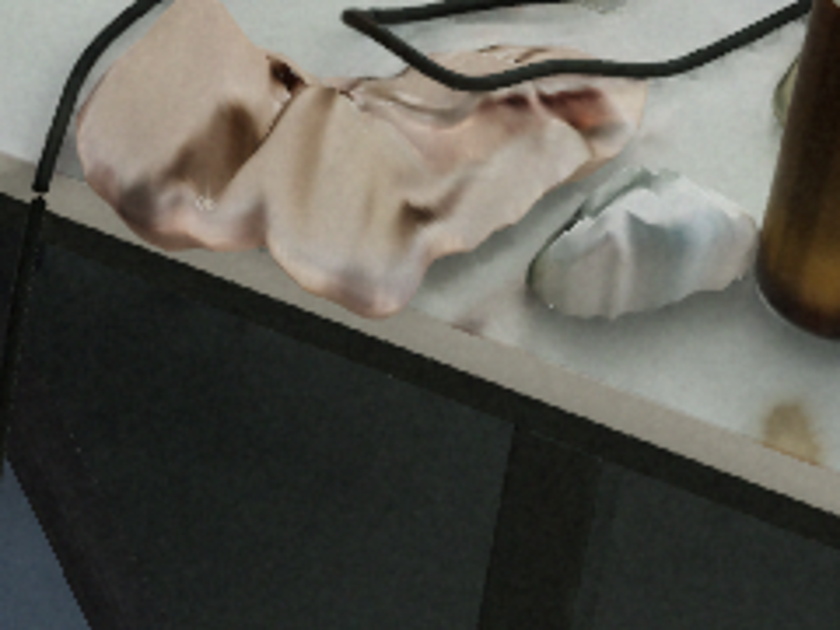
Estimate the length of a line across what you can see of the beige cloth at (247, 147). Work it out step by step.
Real span ≈ 18.9 cm
Edges: (77, 112), (534, 206)
Apparent span = √((534 - 77)² + (206 - 112)²) = 467 px
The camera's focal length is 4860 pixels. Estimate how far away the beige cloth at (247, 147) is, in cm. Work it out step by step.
Depth = focal length · real span / apparent span = 4860 · 18.9 / 467 = 196.7 cm
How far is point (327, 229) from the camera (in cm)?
192.9
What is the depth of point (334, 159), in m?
1.959
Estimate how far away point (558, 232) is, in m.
1.940
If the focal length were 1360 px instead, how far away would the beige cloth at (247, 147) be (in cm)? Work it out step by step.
Depth = focal length · real span / apparent span = 1360 · 18.9 / 467 = 55.0 cm
